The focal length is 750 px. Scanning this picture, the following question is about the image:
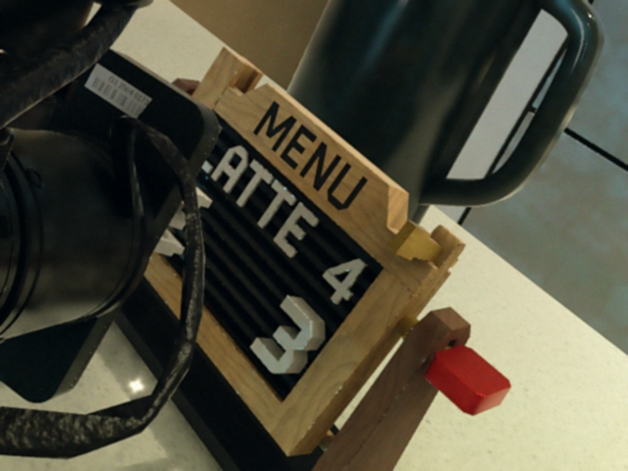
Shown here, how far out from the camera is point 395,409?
30.3 cm

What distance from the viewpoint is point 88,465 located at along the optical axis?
1.041 feet

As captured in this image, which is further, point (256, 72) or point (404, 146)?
point (404, 146)

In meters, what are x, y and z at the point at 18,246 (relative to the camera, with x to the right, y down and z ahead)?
(-0.065, 0.002, 0.166)

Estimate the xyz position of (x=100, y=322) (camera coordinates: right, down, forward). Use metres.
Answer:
(-0.067, 0.027, 0.238)

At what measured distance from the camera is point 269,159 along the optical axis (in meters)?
0.357

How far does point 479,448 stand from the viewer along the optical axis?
1.457 feet

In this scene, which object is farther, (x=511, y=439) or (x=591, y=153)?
(x=591, y=153)

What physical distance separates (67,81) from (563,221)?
1.886 meters

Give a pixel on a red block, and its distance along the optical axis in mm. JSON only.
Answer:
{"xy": [478, 381], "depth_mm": 285}

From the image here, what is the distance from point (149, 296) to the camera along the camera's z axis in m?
0.415

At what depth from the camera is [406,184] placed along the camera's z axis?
52.3cm

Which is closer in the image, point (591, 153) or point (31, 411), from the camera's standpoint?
point (31, 411)

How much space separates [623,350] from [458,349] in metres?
1.679

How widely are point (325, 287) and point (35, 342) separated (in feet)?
0.439

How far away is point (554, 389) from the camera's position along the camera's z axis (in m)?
0.545

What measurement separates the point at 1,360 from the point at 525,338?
0.444m

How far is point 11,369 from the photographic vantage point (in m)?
0.242
